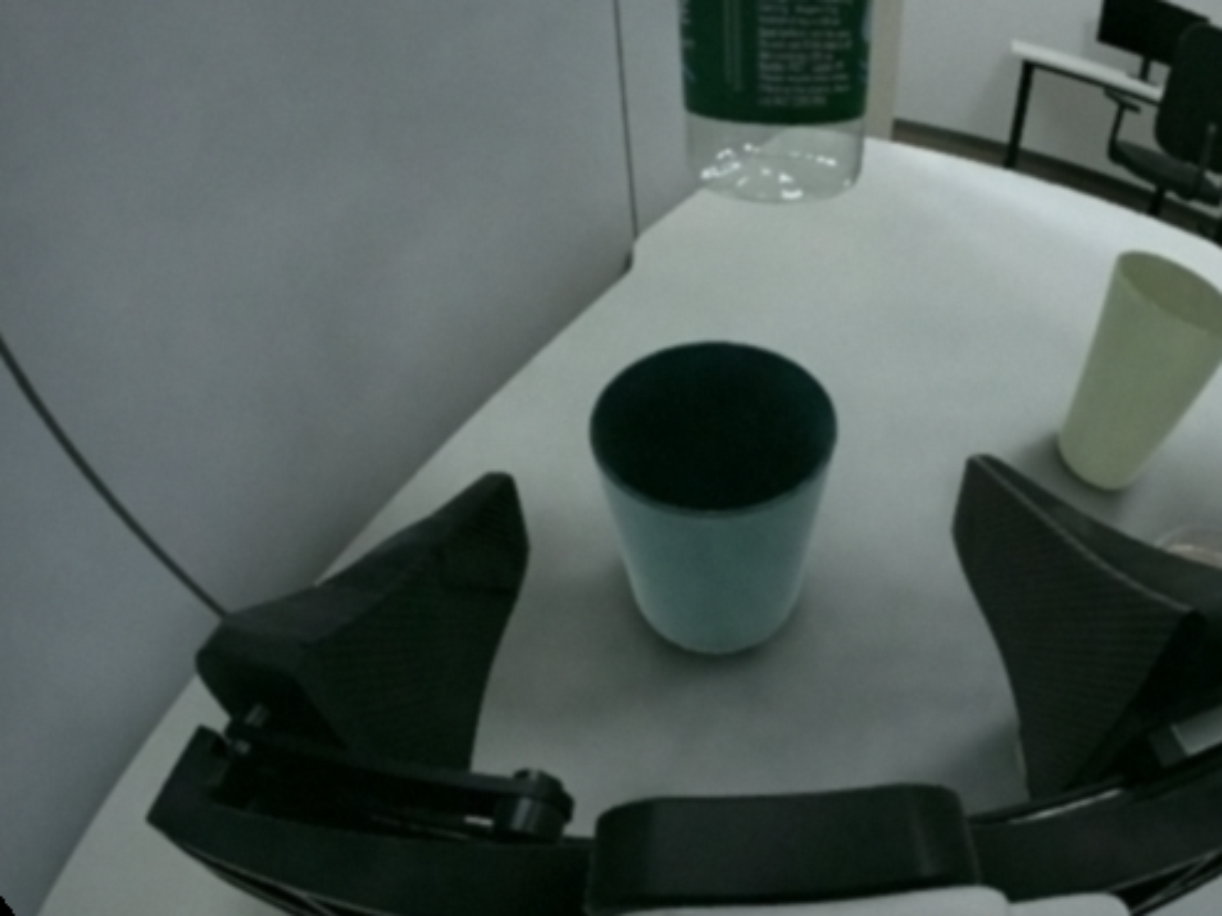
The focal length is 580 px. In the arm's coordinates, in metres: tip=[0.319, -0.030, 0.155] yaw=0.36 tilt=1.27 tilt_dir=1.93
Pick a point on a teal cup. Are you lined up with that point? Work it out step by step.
Teal cup: pixel (689, 477)
Where the gripper would land if it went straight down: (733, 691)
Gap right in the picture ~ -0.016 m
Gap up in the picture ~ 0.077 m
Picture right, in the arm's axes = (cos(yaw), sin(yaw)) = (cos(0.36), sin(0.36)) = (0.936, 0.352)
Picture up, in the arm's axes = (-sin(yaw), cos(yaw)) = (-0.352, 0.936)
Move = gap right * picture right + gap up * picture up = -0.016 * (0.936, 0.352) + 0.077 * (-0.352, 0.936) = (-0.042, 0.066) m
New position = tip + move = (0.319, -0.030) + (-0.042, 0.066) = (0.277, 0.036) m
Length of the move = sqrt((-0.042)**2 + 0.066**2) = 0.078 m
Lined up (within 0.02 m)? 0.078 >= 0.02, so no
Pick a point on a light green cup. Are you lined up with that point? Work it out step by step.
Light green cup: pixel (1122, 381)
Where the gripper would land if it went straight down: (733, 691)
Gap right in the picture ~ 0.185 m
Gap up in the picture ~ 0.099 m
Picture right, in the arm's axes = (cos(yaw), sin(yaw)) = (cos(0.36), sin(0.36)) = (0.936, 0.352)
Picture up, in the arm's axes = (-sin(yaw), cos(yaw)) = (-0.352, 0.936)
Move = gap right * picture right + gap up * picture up = 0.185 * (0.936, 0.352) + 0.099 * (-0.352, 0.936) = (0.138, 0.158) m
New position = tip + move = (0.319, -0.030) + (0.138, 0.158) = (0.457, 0.128) m
Length of the move = sqrt(0.138**2 + 0.158**2) = 0.210 m
Lined up (within 0.02 m)? 0.210 >= 0.02, so no
